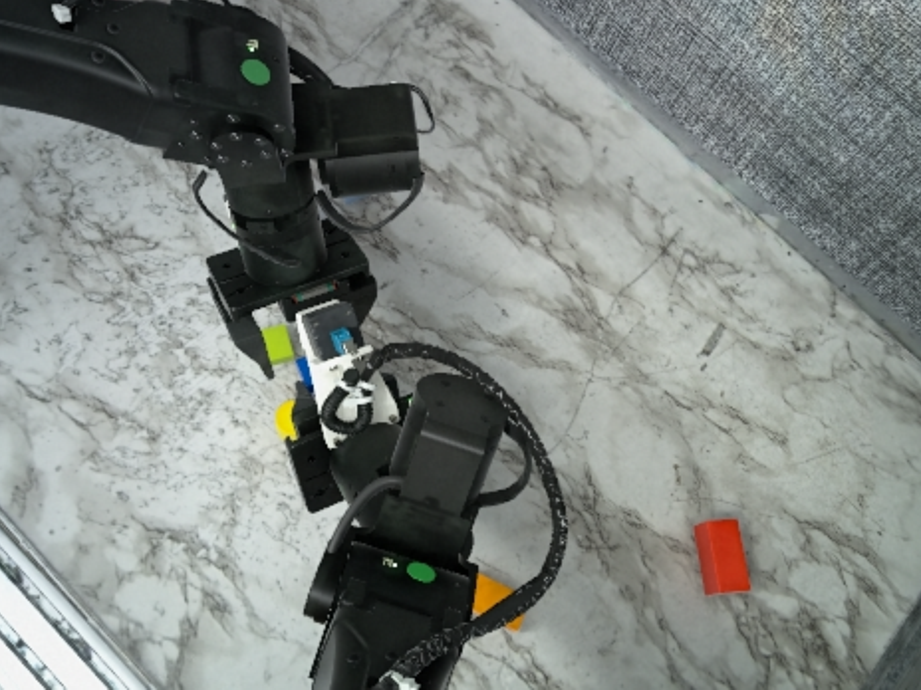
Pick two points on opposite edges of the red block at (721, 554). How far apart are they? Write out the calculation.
Actual size ≈ 6.2 cm
Edges: (715, 519), (728, 594)
Size in the image = √((728 − 715)² + (594 − 519)²) = 76 px
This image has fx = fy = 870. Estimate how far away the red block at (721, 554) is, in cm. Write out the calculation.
Distance = focal length × actual size / size in the image = 870 × 6.2 / 76 = 71.0 cm
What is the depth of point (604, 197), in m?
0.89
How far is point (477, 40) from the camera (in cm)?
93.0
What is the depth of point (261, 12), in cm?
89.4
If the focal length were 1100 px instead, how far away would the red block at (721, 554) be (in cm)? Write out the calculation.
Distance = focal length × actual size / size in the image = 1100 × 6.2 / 76 = 89.7 cm
